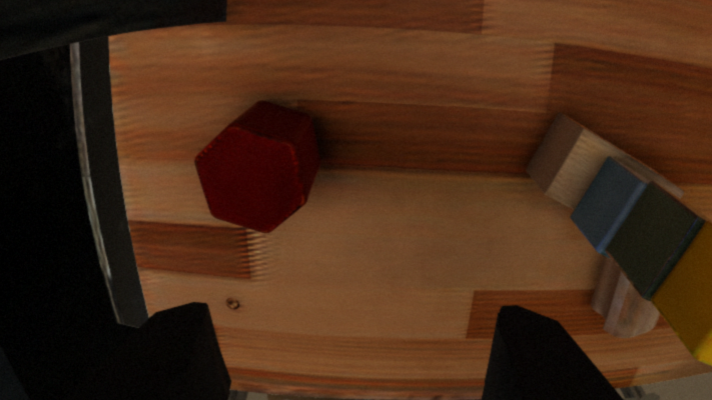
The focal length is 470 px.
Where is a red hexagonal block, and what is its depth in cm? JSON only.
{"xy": [241, 190], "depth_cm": 16.0}
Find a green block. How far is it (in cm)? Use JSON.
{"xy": [658, 222], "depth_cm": 12.9}
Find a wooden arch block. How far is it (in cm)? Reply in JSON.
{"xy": [571, 172], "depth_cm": 17.2}
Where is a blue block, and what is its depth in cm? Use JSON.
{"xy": [612, 181], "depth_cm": 15.9}
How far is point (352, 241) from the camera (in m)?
0.214
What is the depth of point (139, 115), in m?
0.192
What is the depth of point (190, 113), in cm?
19.2
